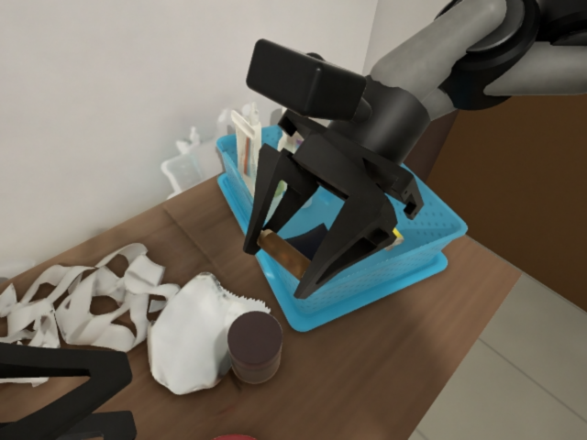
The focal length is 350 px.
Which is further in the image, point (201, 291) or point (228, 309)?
point (201, 291)

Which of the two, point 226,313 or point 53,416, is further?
point 226,313

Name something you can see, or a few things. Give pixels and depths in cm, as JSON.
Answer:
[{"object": "brown thread spool", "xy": [274, 248], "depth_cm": 24.8}, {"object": "white crumpled pouch", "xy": [204, 346], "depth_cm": 36.8}, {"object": "tangled white elastic band", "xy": [130, 285], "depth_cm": 40.9}, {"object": "dark round jar", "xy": [253, 379], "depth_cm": 35.5}]

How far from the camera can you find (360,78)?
0.537ft

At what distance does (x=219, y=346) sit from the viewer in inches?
14.55

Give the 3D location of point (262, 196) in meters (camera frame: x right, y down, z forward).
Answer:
(-0.021, -0.016, 0.241)

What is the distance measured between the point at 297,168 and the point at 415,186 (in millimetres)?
84

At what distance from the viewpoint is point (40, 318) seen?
1.256ft

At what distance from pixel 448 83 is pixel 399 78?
1.47 inches

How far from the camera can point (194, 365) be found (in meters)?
0.35

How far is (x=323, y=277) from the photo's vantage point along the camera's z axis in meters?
0.24

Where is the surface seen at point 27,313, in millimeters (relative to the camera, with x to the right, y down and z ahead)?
(-295, 103, 389)

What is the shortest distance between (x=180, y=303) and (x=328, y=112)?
32.4 centimetres

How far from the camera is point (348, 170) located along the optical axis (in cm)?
21.0

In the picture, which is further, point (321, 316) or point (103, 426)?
point (321, 316)

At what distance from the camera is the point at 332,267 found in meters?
0.24

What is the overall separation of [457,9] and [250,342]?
0.30 meters

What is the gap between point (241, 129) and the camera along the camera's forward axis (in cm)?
45.0
